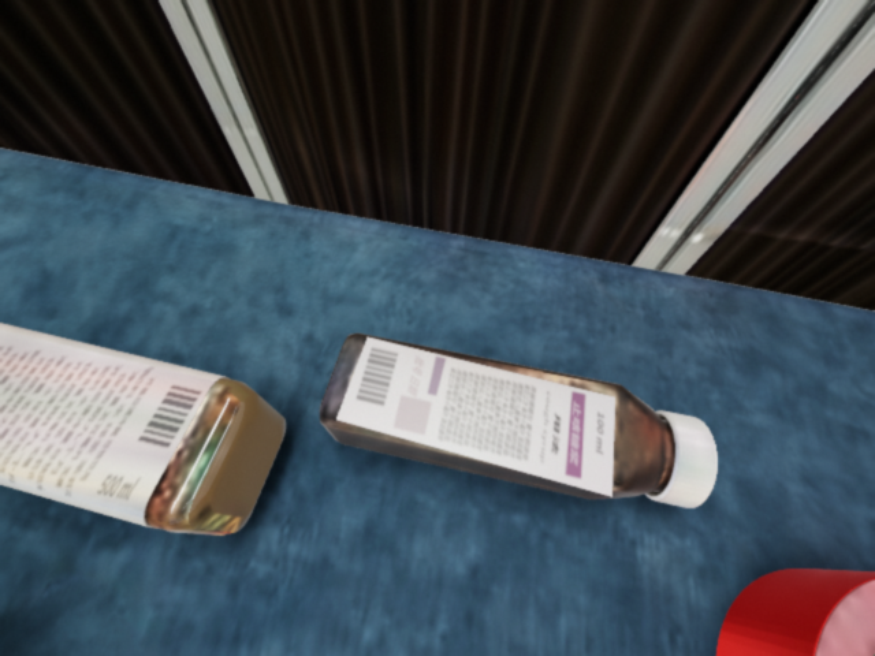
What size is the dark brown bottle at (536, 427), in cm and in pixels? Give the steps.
Physical span ≈ 14.2 cm
Endpoints: (328, 386), (675, 455)
Span in pixels = √((675 - 328)² + (455 - 386)²) = 354 px
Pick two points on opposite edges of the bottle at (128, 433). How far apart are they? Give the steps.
Physical span ≈ 5.7 cm
Endpoints: (109, 516), (147, 358)
Span in pixels = √((147 - 109)² + (516 - 358)²) = 163 px
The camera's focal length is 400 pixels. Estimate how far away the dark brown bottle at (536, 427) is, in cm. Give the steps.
Depth = focal length · physical span / span in pixels = 400 · 14.2 / 354 = 16.0 cm
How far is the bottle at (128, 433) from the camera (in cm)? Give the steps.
Depth = focal length · physical span / span in pixels = 400 · 5.7 / 163 = 14.0 cm
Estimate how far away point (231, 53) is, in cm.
41.9
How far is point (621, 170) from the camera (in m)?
0.326
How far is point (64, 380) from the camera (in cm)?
15.1
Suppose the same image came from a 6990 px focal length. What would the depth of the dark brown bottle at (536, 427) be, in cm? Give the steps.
Depth = focal length · physical span / span in pixels = 6990 · 14.2 / 354 = 280.4 cm
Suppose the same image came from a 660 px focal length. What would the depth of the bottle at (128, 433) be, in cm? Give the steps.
Depth = focal length · physical span / span in pixels = 660 · 5.7 / 163 = 23.1 cm
